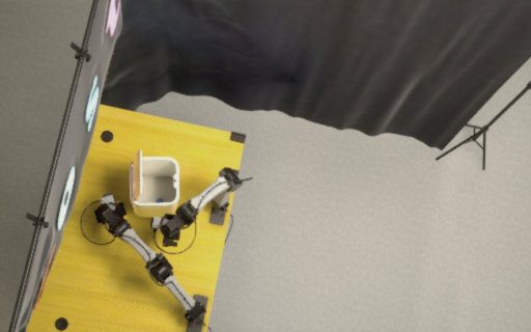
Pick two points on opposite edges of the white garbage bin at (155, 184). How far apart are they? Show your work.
Physical span ≈ 21.7 cm
Edge pixels: (129, 183), (179, 183)
Apparent span = 179 - 129 = 50 px
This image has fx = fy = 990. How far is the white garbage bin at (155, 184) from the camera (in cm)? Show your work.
Distance from the camera = focal length · physical span / apparent span = 990 · 21.7 / 50 = 429.7 cm
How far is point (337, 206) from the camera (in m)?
5.46
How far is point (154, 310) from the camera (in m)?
4.48
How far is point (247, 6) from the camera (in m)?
4.28
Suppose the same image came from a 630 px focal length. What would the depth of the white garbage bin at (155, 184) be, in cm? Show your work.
Distance from the camera = focal length · physical span / apparent span = 630 · 21.7 / 50 = 273.4 cm
